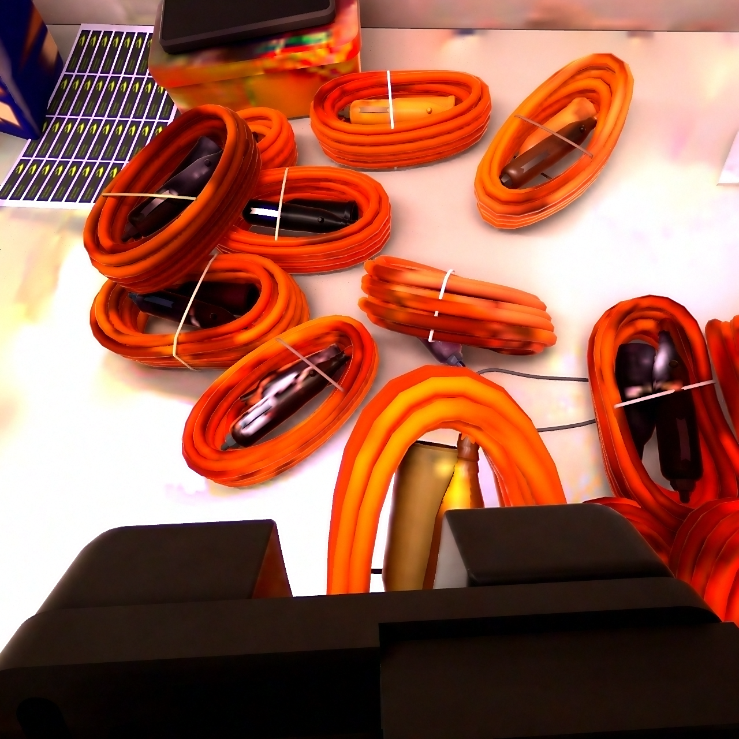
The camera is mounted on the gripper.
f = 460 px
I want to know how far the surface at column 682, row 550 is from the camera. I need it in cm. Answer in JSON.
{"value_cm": 21.8}

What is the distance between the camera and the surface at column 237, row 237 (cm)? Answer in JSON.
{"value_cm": 34.5}

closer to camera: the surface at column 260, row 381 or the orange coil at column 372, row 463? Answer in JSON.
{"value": "orange coil at column 372, row 463"}

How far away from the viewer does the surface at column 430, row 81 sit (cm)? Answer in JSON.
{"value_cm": 38.7}

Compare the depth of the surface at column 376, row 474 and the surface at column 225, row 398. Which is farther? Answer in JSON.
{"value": "surface at column 225, row 398"}

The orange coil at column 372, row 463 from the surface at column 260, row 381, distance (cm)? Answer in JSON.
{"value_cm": 17.4}

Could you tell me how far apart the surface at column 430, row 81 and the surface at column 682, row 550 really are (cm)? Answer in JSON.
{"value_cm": 37.9}

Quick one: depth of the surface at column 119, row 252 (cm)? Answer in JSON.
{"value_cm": 30.6}

